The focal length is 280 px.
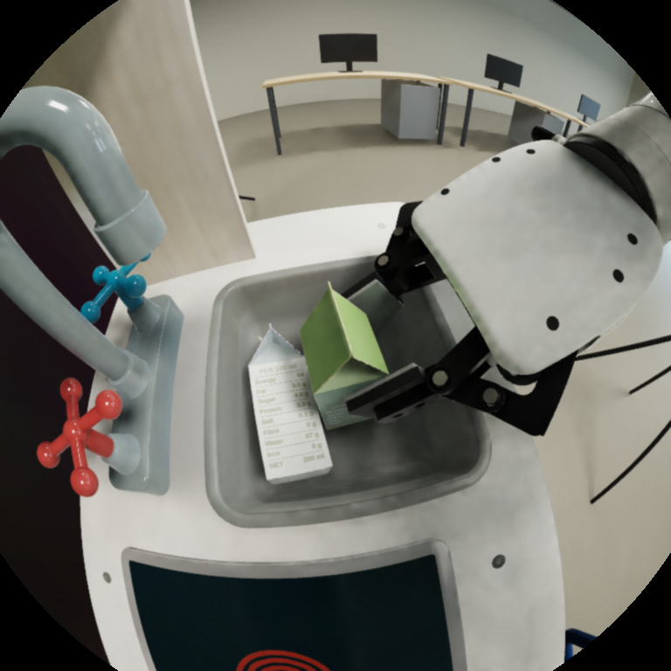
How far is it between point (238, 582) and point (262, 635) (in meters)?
0.032

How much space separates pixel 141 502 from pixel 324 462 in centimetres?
11.2

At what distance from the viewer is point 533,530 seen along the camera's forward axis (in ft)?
0.299

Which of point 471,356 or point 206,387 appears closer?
point 471,356

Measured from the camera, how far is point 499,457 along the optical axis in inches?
4.58

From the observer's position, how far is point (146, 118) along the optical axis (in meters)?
0.094

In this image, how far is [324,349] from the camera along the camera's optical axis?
120mm

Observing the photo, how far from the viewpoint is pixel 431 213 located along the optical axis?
4.63 inches

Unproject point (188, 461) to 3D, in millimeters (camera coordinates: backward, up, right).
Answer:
(-124, -68, -80)

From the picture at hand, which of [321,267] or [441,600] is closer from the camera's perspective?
[441,600]

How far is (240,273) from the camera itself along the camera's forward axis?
0.644 feet

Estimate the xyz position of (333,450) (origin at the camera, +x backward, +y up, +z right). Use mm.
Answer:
(-178, -79, -2)

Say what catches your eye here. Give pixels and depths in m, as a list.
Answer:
- white milk box (286, 400): 0.158 m
- red faucet handle (111, 405): 0.080 m
- blue faucet handle (129, 292): 0.110 m
- faucet spout (85, 165): 0.040 m

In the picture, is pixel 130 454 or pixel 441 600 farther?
pixel 130 454

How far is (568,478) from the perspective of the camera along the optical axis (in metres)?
0.698

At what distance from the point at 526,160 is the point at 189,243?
0.218 meters

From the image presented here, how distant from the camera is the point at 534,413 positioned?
83 millimetres

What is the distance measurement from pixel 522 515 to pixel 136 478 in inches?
7.74
